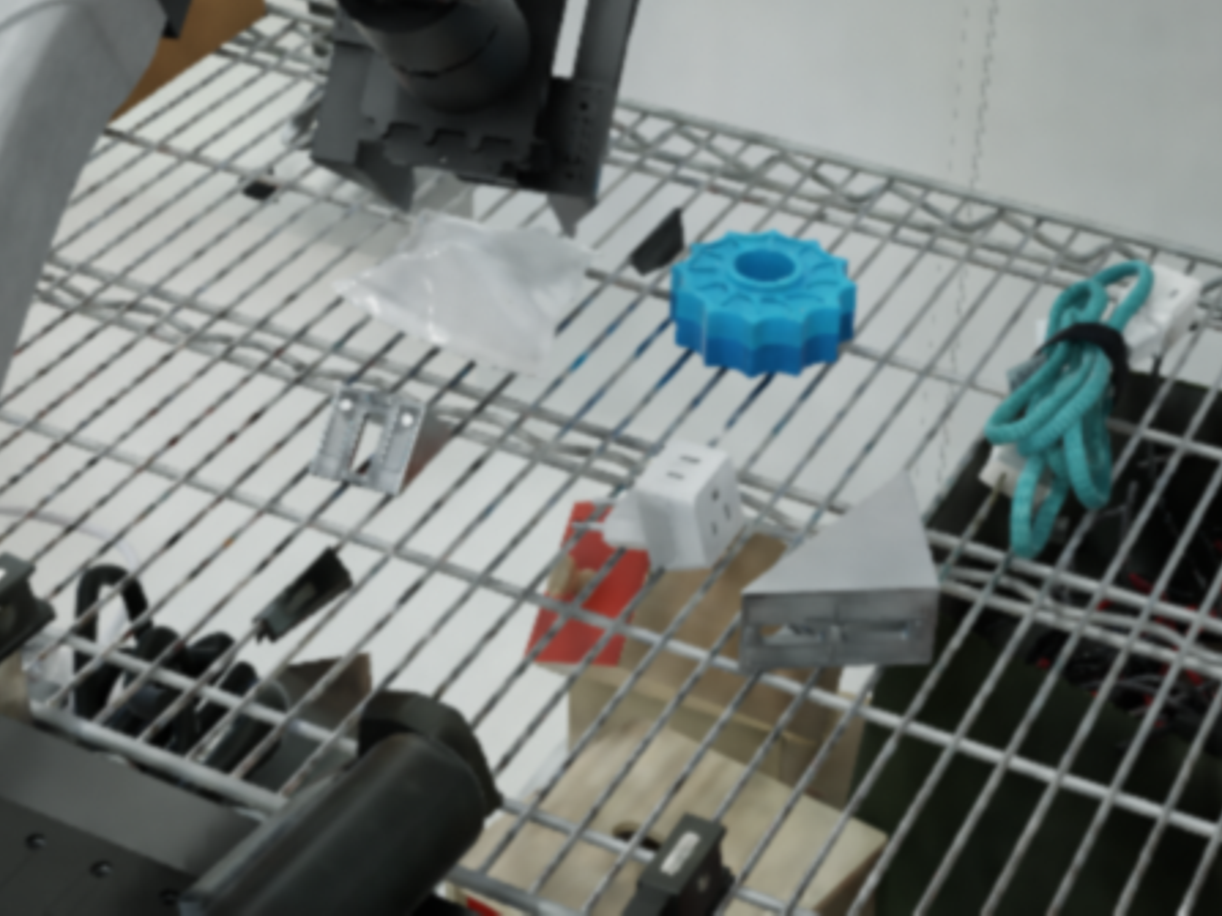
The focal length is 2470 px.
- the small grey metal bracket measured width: 46 mm.
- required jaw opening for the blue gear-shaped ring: 83 mm.
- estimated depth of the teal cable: 1008 mm.
